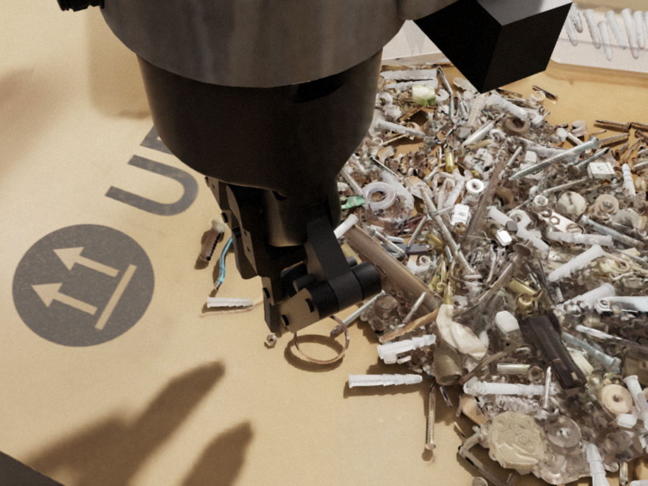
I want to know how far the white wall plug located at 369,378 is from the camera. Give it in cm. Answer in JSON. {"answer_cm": 34.6}
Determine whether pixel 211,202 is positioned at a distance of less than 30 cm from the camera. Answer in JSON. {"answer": false}
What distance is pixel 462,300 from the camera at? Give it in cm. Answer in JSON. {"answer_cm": 37.0}
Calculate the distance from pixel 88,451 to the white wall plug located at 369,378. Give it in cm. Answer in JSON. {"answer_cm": 14.3}
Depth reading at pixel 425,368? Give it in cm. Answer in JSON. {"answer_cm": 35.3}
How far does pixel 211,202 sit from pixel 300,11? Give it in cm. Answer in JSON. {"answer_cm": 27.6}
